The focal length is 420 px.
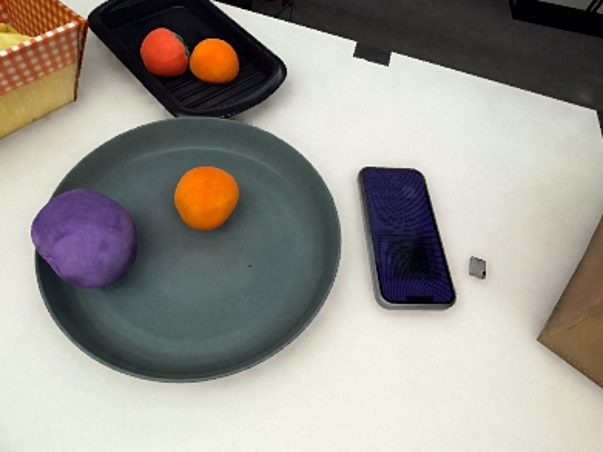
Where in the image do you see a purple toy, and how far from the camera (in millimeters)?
(79, 252), 294 millimeters

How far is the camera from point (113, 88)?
0.462m

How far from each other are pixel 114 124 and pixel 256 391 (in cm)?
31.1

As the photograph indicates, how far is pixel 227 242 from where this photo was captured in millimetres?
379

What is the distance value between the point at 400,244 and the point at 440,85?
262 millimetres

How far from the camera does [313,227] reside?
0.395 meters

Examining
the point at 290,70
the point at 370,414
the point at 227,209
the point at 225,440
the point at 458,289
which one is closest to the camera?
the point at 225,440

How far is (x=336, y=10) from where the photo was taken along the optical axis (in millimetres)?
1922

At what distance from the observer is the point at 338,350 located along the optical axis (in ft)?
1.155

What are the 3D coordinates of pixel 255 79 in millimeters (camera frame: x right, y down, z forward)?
(-57, -181, 498)

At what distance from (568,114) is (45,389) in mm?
636

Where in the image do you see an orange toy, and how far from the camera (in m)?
[213,199], 0.350 m

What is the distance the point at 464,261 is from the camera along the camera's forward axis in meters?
0.413

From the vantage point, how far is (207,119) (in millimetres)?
410

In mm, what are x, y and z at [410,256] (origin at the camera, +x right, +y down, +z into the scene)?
(99, 27, 392)

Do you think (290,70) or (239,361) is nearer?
(239,361)

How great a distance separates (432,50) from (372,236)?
1.742 m

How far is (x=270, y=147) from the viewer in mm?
417

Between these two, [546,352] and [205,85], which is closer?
[546,352]

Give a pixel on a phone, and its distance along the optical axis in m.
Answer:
(395, 273), 0.381 m
